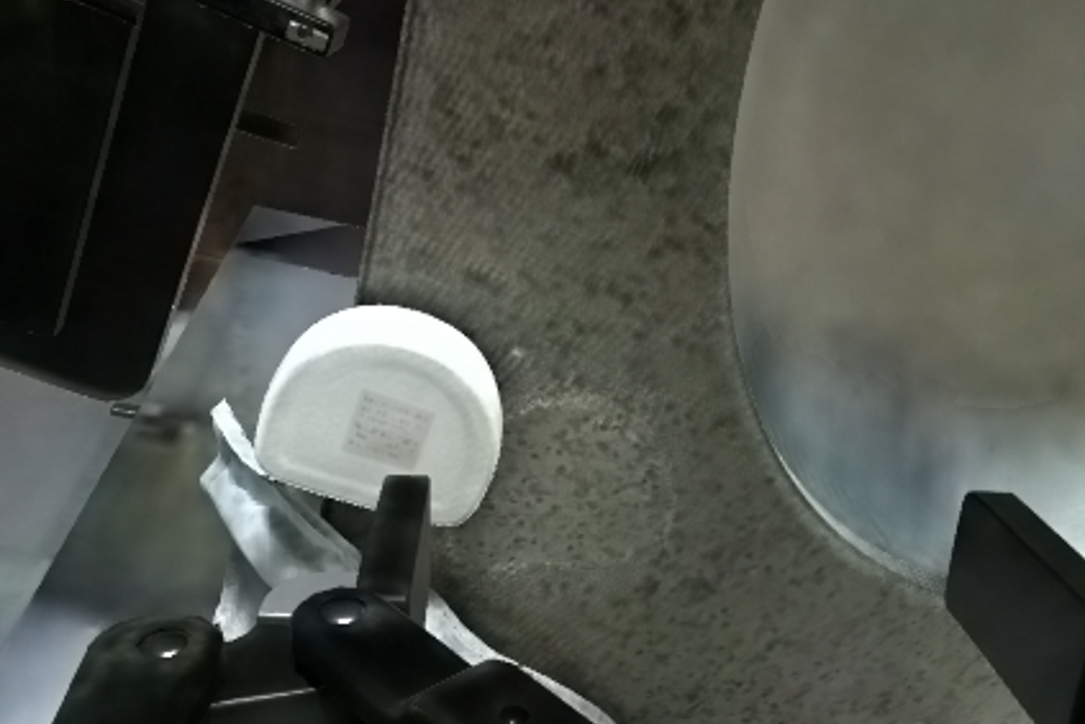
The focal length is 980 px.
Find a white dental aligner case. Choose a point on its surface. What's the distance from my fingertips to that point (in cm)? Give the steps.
Where the fingertips would meet: pixel (676, 501), depth ≈ 17.1 cm
White dental aligner case: pixel (434, 386), depth ≈ 30.6 cm
Ahead = object depth - fingertip depth = 30.6 - 17.1 = 13.5 cm
Right of the fingertips ≈ -5.0 cm
Down from the fingertips ≈ -2.0 cm
Straight-line distance = √(ahead² + right² + down²) = √(13.5² + (-5.0)² + (-2.0)²) = 14.5 cm
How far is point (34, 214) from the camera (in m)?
0.41
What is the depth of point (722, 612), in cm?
39.2
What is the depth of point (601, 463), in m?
0.36
